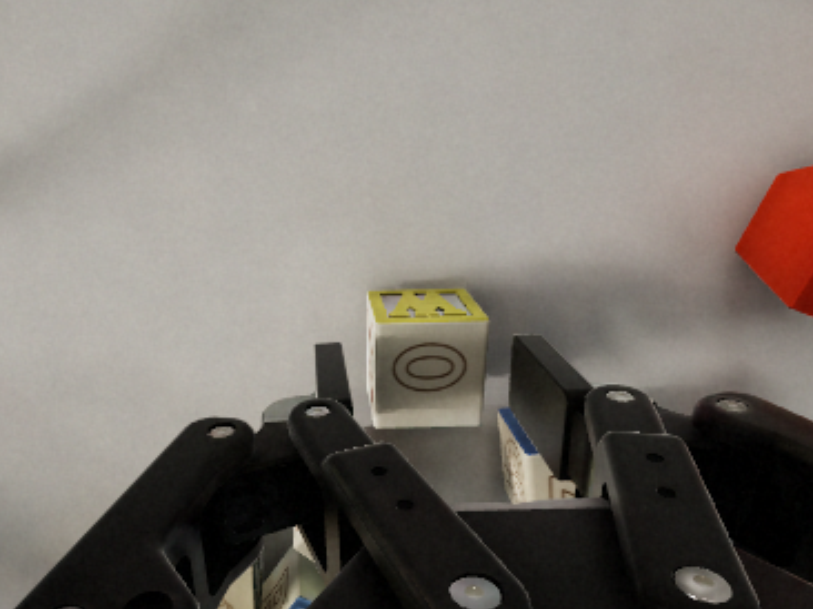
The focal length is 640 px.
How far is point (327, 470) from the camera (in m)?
0.100
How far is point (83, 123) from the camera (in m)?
0.174
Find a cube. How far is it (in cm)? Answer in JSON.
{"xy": [445, 361], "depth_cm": 16.6}
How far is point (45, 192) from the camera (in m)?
0.181
